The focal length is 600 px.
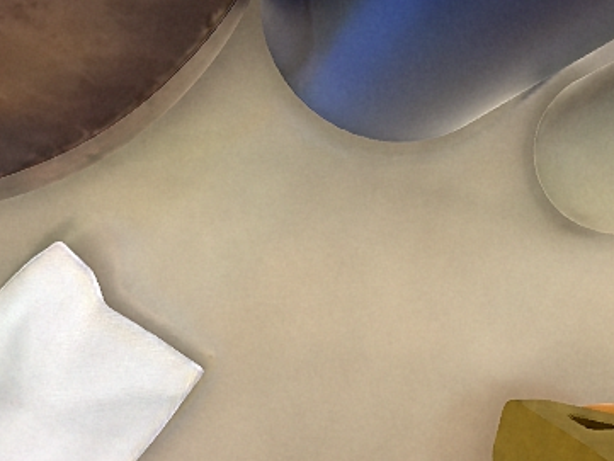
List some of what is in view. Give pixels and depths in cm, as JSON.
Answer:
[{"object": "white tissue", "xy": [87, 390], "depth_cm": 21.3}]

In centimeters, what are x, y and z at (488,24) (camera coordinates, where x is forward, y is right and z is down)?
(16.1, 4.3, -5.1)

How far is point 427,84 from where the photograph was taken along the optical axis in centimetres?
20.1

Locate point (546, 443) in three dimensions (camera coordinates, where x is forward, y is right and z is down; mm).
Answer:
(88, 32, 29)

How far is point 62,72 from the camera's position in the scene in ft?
0.663

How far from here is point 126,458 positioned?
220 millimetres

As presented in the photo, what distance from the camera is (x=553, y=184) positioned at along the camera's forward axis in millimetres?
269

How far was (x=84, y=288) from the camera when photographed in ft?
0.724

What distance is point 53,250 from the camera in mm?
216

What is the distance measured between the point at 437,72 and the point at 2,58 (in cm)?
14.4

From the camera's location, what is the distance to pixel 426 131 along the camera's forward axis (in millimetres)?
252

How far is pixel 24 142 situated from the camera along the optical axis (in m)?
0.197
